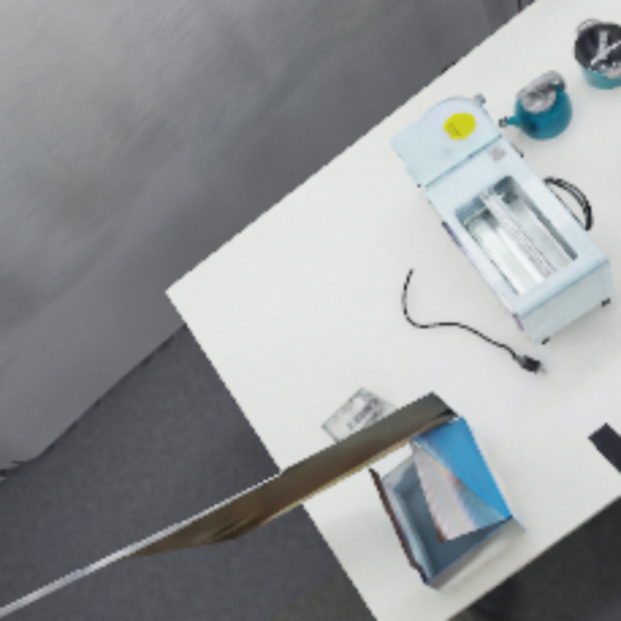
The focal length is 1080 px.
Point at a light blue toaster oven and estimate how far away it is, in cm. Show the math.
Position in the image: (456, 180)
Edge pixels: (433, 106), (588, 311)
Apparent span = √((588 − 433)² + (311 − 106)²) = 257 px
True span ≈ 48.4 cm
Distance = focal length × true span / apparent span = 1080 × 48.4 / 257 = 203.4 cm
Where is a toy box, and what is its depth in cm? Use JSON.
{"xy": [448, 478], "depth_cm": 186.9}
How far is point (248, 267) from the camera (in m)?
2.391
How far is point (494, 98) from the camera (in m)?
2.294
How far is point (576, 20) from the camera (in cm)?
228.4
